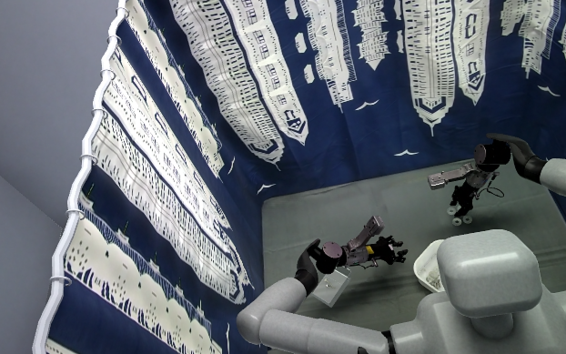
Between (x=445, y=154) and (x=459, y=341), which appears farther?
(x=445, y=154)

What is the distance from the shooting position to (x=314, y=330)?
3.380 feet

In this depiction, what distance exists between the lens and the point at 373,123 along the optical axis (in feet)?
5.184

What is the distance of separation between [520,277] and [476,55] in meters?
0.782

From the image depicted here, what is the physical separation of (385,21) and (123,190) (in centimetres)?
83.1

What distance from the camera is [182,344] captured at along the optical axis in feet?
3.037

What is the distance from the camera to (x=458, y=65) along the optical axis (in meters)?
1.359

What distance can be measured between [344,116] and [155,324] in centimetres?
93.8

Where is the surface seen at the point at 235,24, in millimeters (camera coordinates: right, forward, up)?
(-119, 1198, 381)

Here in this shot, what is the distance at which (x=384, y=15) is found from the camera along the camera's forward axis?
1.258 metres

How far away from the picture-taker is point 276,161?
1.664 m

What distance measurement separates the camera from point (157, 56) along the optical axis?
1122 mm

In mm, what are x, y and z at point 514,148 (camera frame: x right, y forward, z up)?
(606, 1259, 74)

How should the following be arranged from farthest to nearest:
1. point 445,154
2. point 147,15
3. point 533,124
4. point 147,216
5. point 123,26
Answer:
1. point 445,154
2. point 533,124
3. point 147,15
4. point 123,26
5. point 147,216

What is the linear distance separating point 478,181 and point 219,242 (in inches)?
30.17

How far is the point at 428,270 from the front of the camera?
1.537m

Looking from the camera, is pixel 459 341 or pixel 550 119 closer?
pixel 459 341

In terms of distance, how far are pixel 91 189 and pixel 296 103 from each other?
805mm

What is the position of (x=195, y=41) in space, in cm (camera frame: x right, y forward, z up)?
(-22.3, 121.8, 34.4)

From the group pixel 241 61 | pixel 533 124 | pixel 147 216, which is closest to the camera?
pixel 147 216

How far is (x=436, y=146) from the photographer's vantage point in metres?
1.685

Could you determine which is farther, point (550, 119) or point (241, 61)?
point (550, 119)

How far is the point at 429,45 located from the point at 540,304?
71.9 cm
